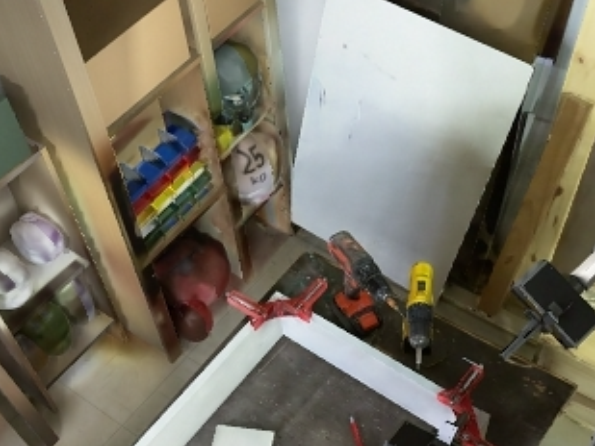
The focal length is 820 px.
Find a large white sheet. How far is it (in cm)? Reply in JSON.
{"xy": [384, 66], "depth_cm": 248.4}
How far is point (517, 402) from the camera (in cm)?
166.6
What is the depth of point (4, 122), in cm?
207.2
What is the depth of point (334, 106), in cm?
268.0
